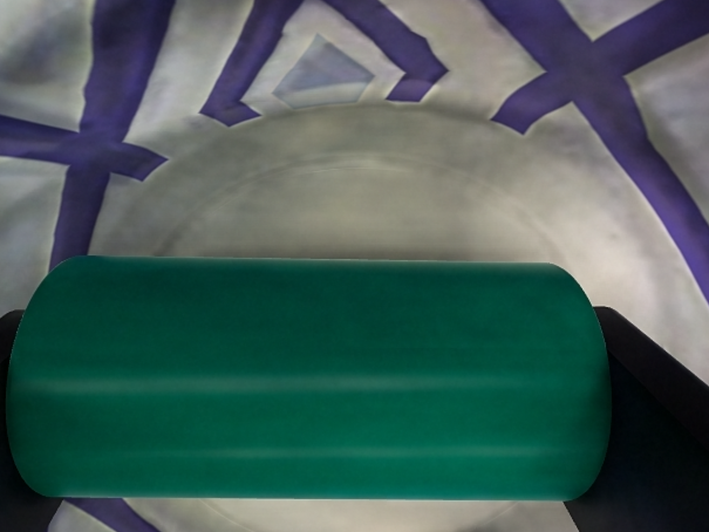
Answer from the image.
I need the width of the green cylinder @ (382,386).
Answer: 1.0 inches
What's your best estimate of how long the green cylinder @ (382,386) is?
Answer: 2.3 inches
